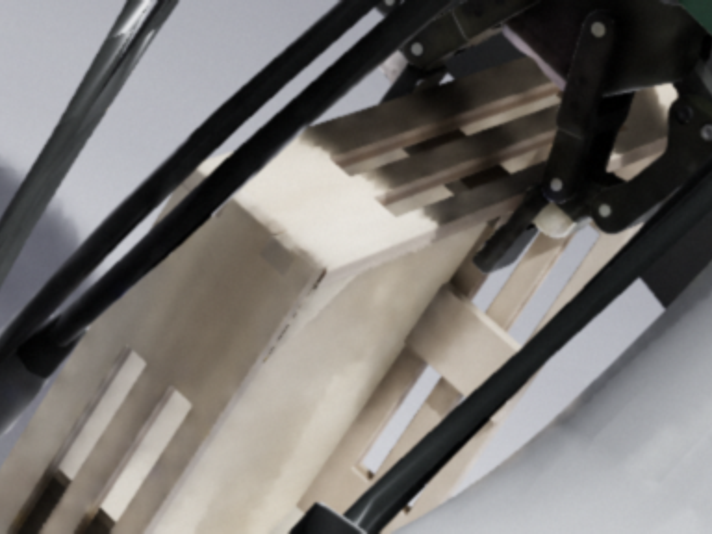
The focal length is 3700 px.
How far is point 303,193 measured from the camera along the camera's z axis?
1.151 metres

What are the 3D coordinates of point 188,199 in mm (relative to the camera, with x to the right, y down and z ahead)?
(-29, -12, 631)

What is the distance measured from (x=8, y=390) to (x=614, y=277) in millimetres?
136

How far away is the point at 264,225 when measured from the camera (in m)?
1.122

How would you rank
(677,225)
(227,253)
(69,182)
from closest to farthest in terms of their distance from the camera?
1. (677,225)
2. (227,253)
3. (69,182)

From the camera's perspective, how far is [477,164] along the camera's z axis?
124.0cm

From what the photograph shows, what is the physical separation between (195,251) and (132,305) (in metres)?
0.030

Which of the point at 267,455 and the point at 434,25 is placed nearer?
the point at 434,25

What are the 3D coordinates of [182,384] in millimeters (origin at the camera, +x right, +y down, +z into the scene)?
(-54, 36, 1147)

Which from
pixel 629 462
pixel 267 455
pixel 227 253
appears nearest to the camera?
pixel 629 462

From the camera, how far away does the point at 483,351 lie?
56.02 inches

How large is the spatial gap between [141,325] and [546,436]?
0.586m

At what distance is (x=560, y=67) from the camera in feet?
4.005

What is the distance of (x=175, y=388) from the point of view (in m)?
1.149

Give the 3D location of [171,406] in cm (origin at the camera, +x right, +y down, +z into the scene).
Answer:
(-6.3, 4.8, 126.7)

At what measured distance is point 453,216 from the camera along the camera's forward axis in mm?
1193

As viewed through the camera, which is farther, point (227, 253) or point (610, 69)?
point (610, 69)

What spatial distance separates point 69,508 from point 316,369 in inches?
8.41

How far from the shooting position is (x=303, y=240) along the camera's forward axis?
112.8 cm

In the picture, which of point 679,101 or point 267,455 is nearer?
point 679,101

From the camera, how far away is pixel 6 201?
63.29 inches

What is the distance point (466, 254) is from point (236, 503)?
0.130 metres

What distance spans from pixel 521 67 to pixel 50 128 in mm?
413
